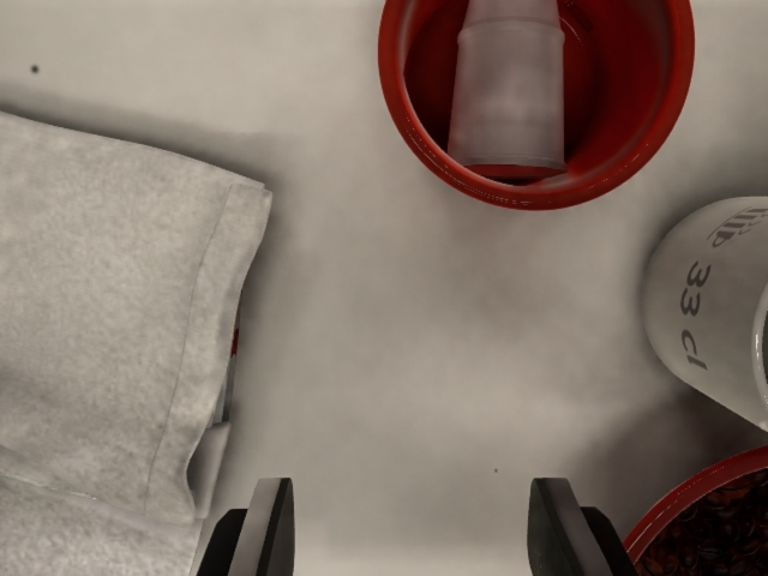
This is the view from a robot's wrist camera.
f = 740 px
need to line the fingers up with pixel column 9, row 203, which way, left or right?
Left.
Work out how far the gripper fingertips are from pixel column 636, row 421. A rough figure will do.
18 centimeters.
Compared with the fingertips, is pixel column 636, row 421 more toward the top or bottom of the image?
Top.
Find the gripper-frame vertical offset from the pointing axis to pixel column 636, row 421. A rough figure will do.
5 centimeters down.
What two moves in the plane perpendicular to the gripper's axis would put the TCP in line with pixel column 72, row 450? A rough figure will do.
13 centimeters left and 5 centimeters down.
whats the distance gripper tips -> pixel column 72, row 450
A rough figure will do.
18 centimeters.
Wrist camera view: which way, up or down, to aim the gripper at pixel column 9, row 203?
Up.
